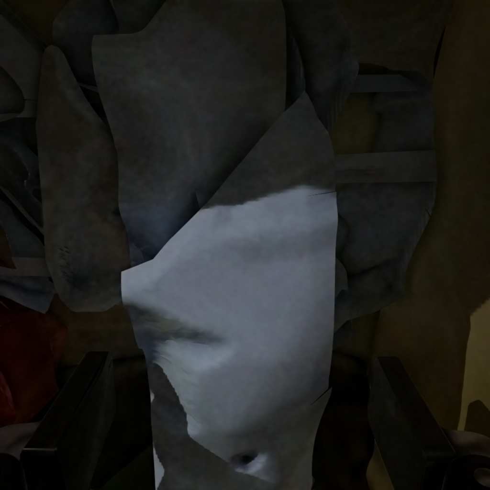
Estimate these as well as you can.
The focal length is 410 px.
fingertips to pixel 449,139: 13.2 centimeters
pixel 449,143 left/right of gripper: Right
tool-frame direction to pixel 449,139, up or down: Up
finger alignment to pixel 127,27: Left by 3.3 centimeters, then up by 9.6 centimeters
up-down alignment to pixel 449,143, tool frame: Up by 5.9 centimeters
